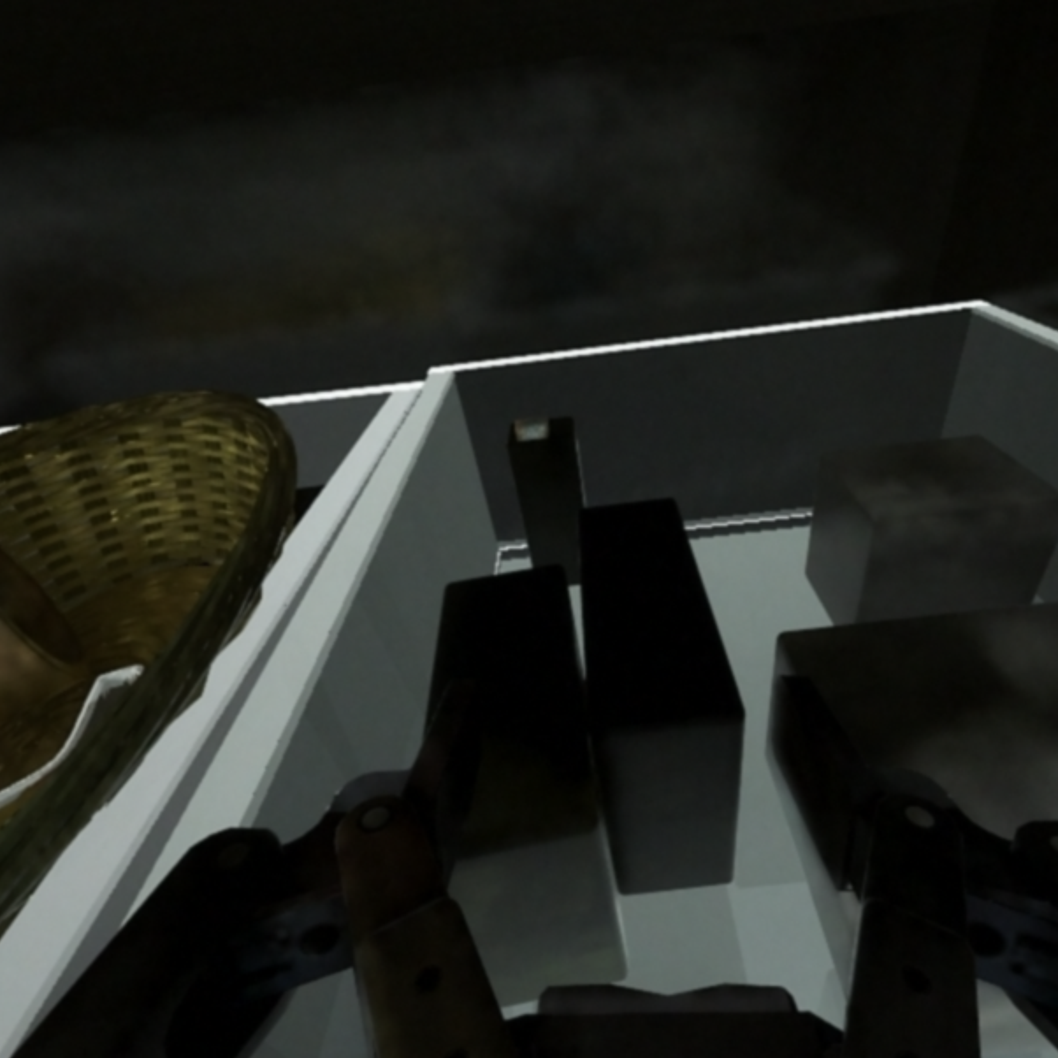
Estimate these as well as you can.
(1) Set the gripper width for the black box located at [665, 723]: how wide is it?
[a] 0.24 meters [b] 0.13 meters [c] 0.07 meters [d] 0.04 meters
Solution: d
